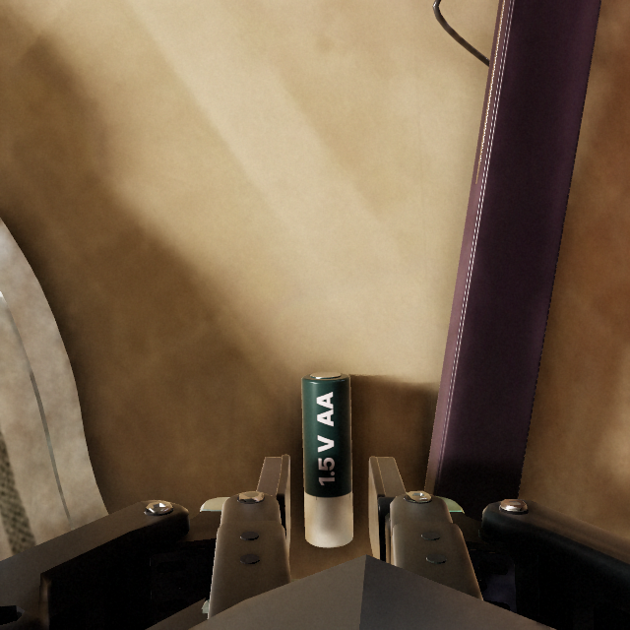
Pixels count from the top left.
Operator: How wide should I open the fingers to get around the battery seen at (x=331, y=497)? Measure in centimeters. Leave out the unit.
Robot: 1.4
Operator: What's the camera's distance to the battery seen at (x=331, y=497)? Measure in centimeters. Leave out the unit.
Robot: 19.8
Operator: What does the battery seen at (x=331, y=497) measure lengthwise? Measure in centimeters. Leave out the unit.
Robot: 5.0
